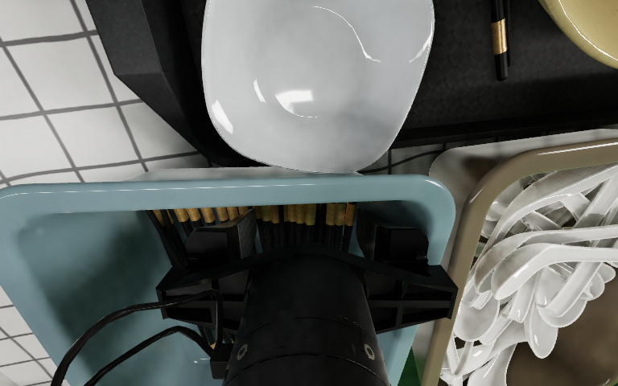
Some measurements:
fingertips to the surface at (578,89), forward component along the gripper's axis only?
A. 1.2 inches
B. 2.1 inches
A.

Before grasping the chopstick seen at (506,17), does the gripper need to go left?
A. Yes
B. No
B.

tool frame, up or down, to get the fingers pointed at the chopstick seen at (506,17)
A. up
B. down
A.

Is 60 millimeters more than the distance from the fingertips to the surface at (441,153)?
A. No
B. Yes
A.

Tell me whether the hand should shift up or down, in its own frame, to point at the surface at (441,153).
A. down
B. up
B.

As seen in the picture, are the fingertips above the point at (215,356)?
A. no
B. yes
B.

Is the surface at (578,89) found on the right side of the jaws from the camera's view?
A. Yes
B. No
A.

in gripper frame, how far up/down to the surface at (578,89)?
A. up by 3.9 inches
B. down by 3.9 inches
A.

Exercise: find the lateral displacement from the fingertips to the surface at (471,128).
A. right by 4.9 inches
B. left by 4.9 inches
A.

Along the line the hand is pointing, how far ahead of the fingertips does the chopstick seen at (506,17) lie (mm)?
8 millimeters

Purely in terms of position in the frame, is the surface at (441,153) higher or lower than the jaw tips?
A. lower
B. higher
B.

